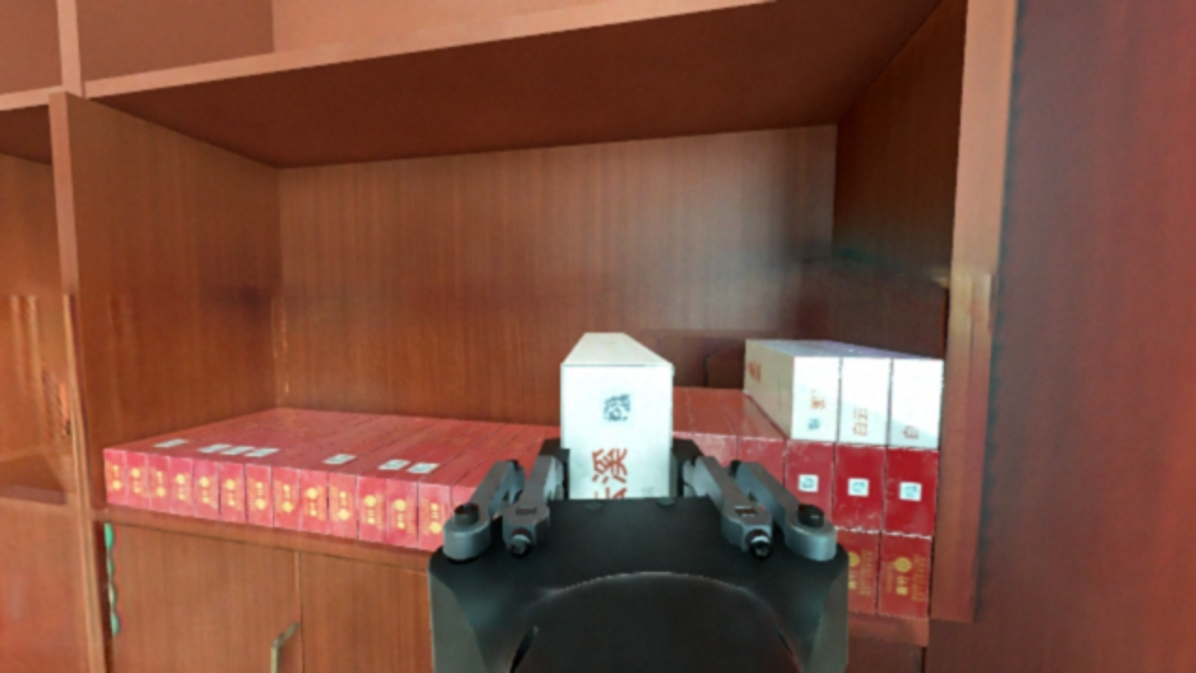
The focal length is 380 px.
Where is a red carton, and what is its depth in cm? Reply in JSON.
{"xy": [185, 483], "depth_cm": 58.7}
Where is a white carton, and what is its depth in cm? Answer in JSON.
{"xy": [632, 378], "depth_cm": 15.4}
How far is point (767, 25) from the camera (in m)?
0.439
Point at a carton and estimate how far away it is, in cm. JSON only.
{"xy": [920, 415], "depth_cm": 38.8}
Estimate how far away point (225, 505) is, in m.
0.576
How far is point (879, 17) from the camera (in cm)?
42.7
